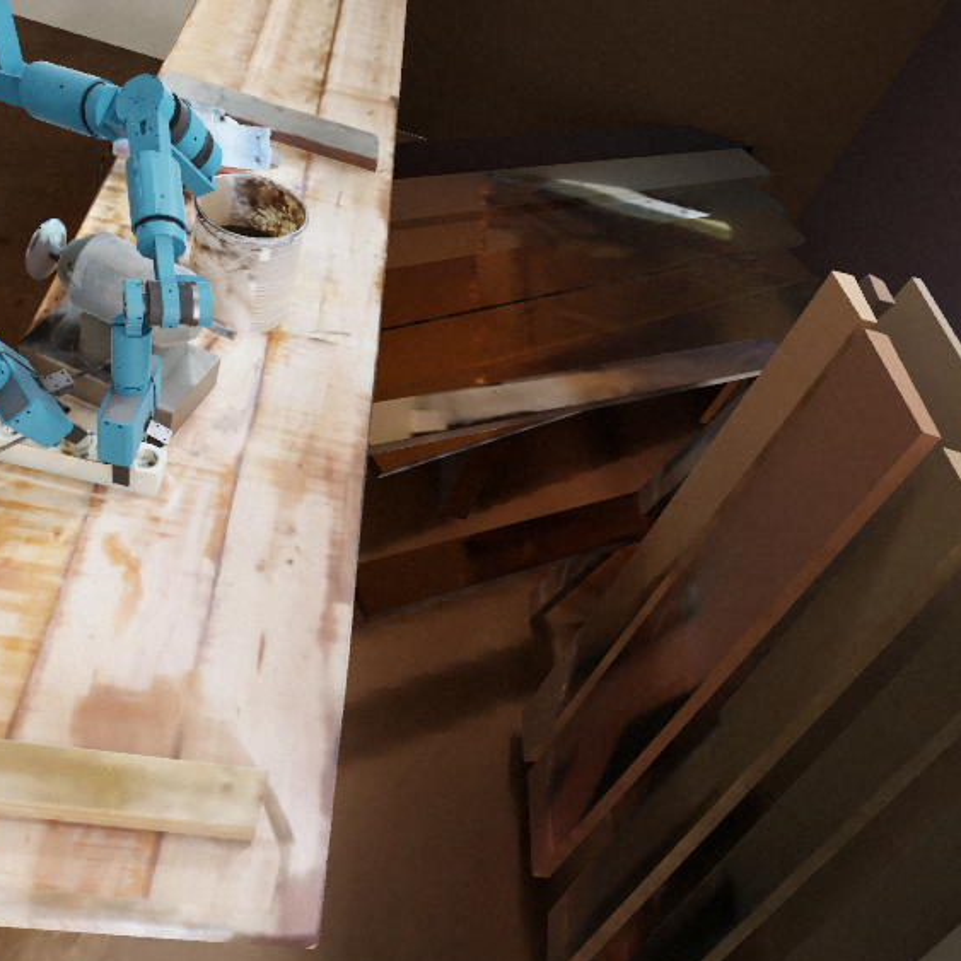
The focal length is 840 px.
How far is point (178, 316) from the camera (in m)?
1.03
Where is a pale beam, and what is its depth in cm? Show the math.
Pixel: (72, 786)
Edge pixels: (37, 817), (45, 744)
Size in the image = √((45 - 37)² + (817 - 744)²) = 73 px
Physical size ≈ 7.7 cm
Depth = focal length × physical size / size in the image = 840 × 7.7 / 73 = 88.6 cm
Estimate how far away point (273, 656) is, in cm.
115.1
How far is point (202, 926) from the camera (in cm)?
92.4
